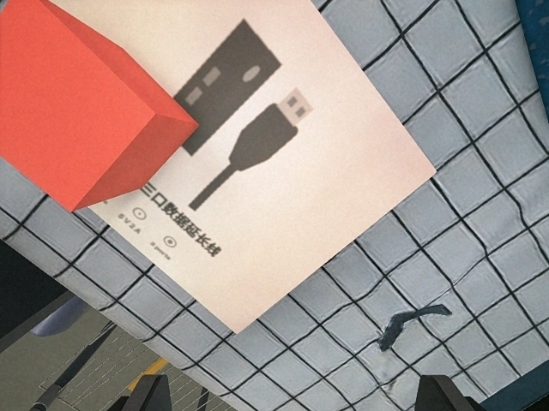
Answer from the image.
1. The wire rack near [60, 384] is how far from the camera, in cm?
about 45.0 cm
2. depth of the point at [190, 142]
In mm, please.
about 128 mm
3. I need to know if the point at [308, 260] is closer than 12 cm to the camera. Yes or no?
no
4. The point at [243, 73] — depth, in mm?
about 120 mm
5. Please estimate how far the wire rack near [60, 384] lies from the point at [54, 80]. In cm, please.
about 62.8 cm
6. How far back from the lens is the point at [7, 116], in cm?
about 7.8 cm
